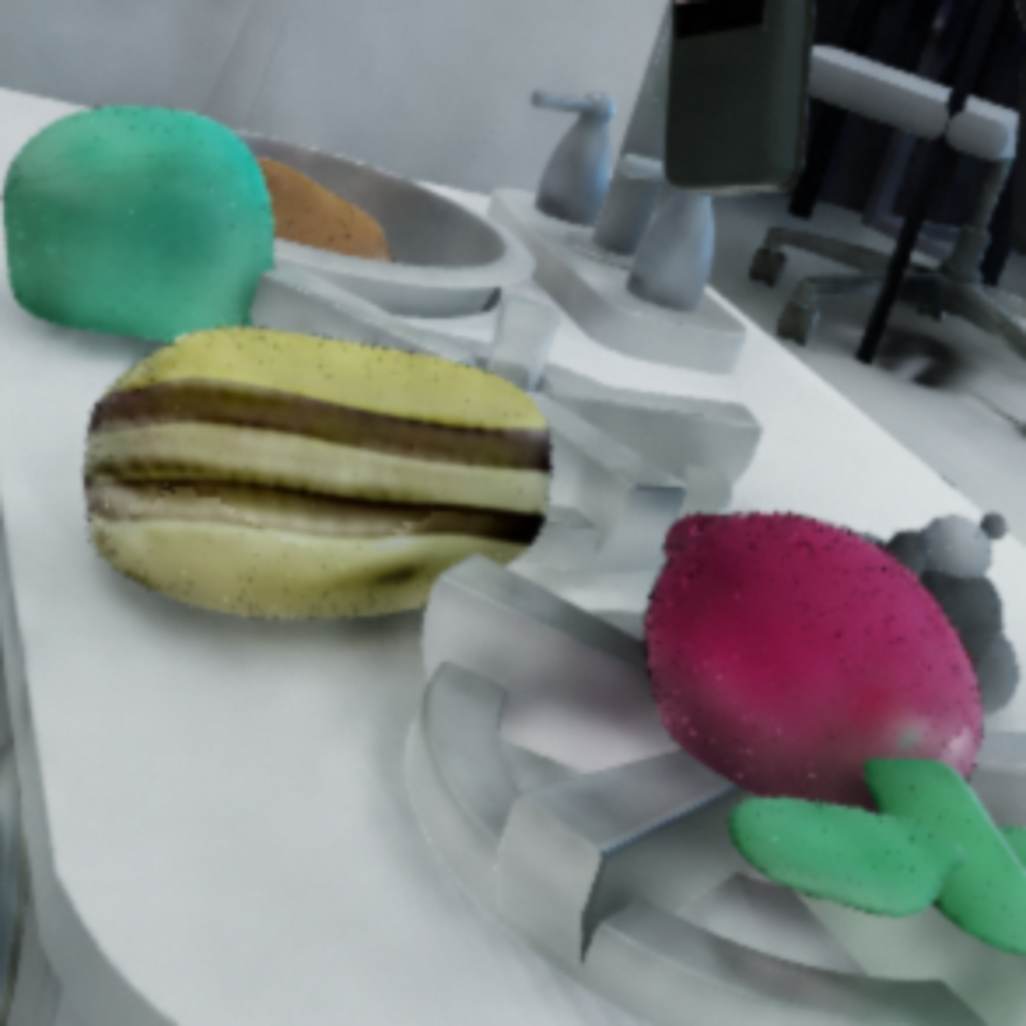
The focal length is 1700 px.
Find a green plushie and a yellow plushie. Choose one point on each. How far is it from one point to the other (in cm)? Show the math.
Green plushie: pixel (183, 190), depth ≈ 42.9 cm
Yellow plushie: pixel (400, 495), depth ≈ 32.4 cm
Difference in the image plane ≈ 10.6 cm
Depth difference = 42.9 − 32.4 = 10.5 cm
Distance = √(difference in the image plane² + depth difference²) = √(10.6² + 10.5²) = 14.9 cm
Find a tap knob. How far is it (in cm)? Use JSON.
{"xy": [670, 250], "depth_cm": 59.0}
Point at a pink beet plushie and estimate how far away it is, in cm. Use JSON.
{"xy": [814, 705], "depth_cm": 26.9}
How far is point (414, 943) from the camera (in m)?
0.253
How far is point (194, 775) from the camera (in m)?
0.275
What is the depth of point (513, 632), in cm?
30.8
